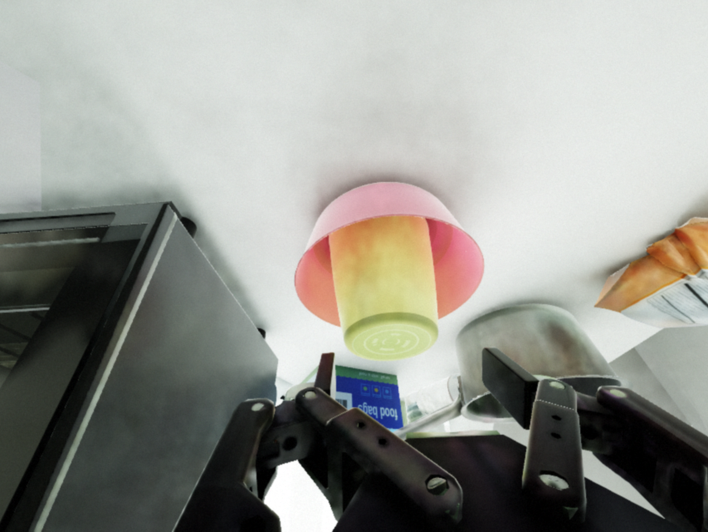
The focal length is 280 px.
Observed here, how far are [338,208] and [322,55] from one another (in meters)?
0.072

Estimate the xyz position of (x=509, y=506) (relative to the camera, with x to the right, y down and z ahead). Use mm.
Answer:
(36, 56, 64)

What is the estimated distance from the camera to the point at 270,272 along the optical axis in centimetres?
24.1

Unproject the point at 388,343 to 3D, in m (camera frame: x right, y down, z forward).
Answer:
(0.020, 0.045, 0.159)

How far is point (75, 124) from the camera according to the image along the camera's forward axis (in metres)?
0.147

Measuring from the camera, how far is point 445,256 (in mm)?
216

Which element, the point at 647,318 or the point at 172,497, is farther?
the point at 647,318

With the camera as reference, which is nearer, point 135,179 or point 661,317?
point 135,179

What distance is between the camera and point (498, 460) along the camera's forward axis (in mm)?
77

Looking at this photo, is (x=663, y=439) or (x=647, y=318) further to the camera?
(x=647, y=318)

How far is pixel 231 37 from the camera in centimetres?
12.2

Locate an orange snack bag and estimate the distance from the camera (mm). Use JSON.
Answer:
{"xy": [688, 266], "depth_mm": 210}

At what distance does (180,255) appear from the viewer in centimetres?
16.3

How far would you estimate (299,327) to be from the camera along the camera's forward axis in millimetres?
315

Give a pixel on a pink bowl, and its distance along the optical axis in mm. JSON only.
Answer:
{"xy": [363, 201], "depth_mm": 154}

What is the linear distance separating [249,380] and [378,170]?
20.4cm

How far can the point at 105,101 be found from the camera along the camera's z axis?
0.139 meters

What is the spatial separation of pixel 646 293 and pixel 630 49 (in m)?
0.196

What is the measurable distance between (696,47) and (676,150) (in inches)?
2.38
